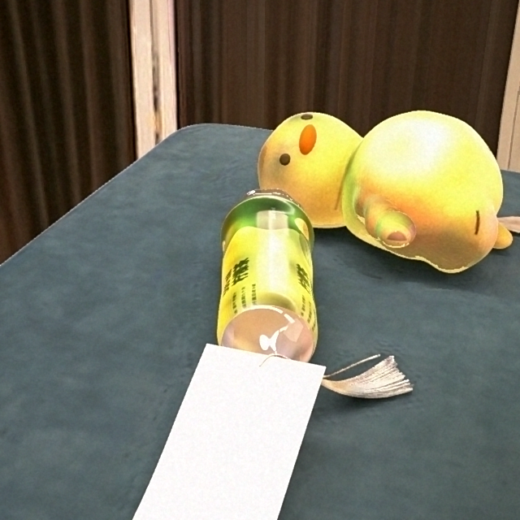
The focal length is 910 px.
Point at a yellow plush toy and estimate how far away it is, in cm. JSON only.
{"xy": [406, 189], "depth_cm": 65.7}
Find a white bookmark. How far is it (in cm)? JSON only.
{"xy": [259, 422], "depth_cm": 48.1}
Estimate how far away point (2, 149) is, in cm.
120.8
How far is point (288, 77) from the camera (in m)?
1.331
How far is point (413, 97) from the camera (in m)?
1.418
